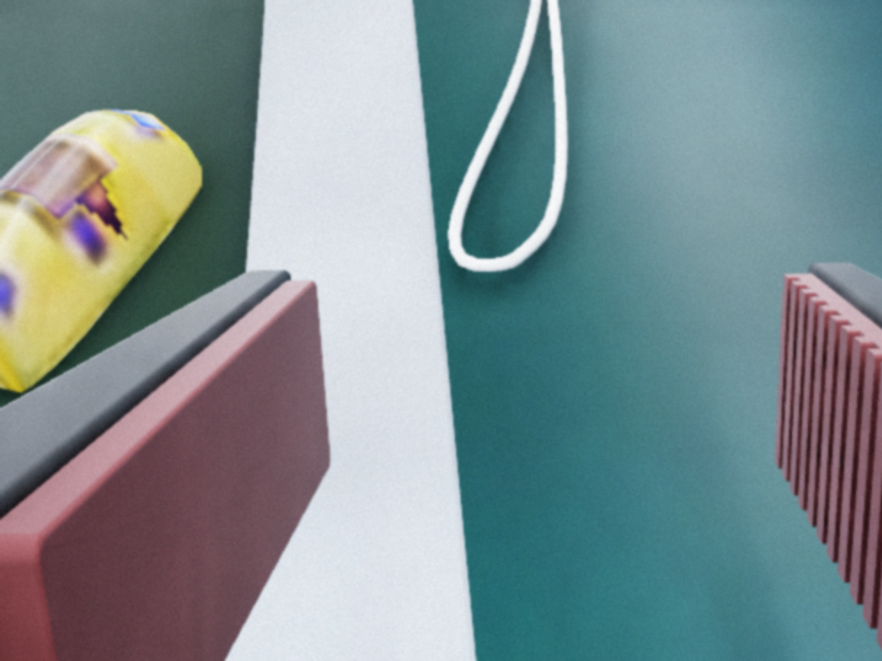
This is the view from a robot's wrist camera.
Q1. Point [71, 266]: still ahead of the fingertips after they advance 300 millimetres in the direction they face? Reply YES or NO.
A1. NO

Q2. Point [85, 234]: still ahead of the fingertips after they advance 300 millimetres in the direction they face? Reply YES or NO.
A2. NO

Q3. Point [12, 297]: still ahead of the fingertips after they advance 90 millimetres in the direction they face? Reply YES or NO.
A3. YES

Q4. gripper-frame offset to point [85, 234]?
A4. The fingertips will meet point [85, 234] after a gripper-frame move of 4.9 inches left, 0.4 inches down and 7.2 inches forward.

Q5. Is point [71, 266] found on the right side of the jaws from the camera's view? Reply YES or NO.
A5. NO

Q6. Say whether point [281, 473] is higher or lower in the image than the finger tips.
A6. Point [281, 473] is lower in the image.

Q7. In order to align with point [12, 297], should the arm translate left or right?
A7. That's left.

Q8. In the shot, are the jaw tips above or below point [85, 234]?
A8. The jaw tips appear below point [85, 234] in the shot.

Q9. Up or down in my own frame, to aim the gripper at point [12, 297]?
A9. The gripper should go down.

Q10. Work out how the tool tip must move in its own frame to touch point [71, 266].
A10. It's 5.0 inches left, 0.8 inches down and 7.0 inches forward in the gripper's frame.

